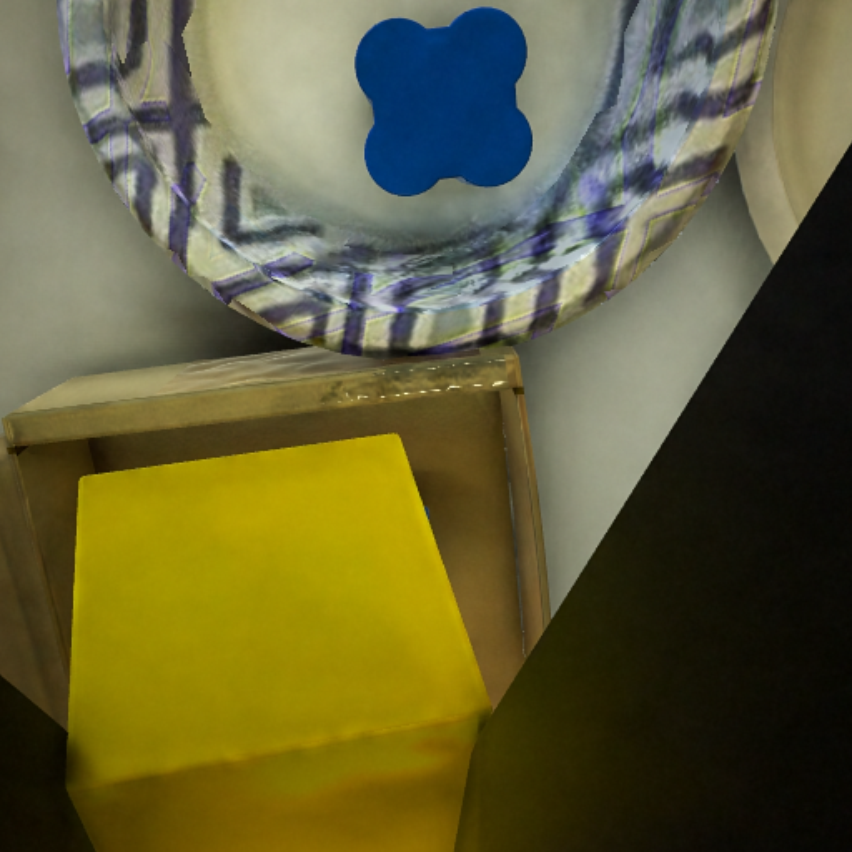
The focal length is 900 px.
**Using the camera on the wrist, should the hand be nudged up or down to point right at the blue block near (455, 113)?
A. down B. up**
B

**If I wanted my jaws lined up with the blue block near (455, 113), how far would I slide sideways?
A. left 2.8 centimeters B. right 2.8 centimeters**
B

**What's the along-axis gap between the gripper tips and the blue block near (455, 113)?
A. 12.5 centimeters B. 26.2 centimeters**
A

